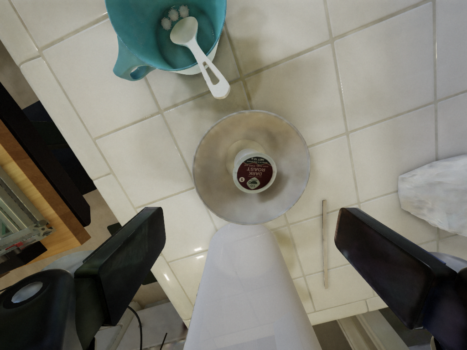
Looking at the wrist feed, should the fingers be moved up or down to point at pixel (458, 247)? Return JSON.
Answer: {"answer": "down"}
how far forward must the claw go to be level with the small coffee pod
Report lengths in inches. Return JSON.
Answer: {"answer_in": 3.6}
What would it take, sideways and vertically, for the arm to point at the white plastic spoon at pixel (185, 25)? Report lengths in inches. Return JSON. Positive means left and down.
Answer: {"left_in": 2.4, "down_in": -6.1}
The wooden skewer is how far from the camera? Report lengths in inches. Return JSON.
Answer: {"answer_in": 10.5}
